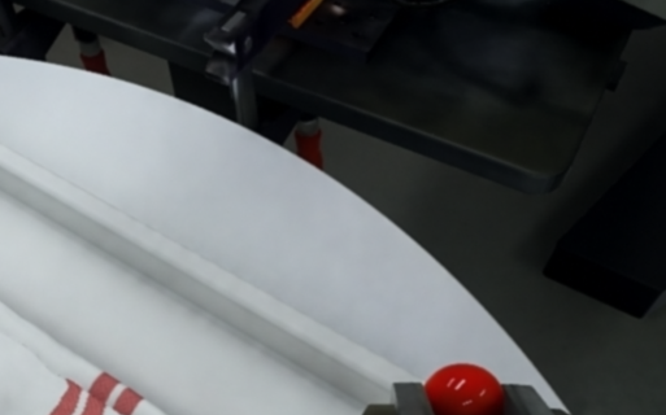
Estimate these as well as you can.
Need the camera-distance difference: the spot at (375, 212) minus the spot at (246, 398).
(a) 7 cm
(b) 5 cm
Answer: a
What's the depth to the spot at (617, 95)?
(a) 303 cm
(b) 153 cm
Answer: b
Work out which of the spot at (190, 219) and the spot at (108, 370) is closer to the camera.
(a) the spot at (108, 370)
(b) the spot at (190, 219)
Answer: a
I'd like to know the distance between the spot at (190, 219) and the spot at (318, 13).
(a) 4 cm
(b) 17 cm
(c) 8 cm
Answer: b
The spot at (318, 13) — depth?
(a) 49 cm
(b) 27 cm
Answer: a
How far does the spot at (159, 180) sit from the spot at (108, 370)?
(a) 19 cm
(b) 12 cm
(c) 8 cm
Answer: b
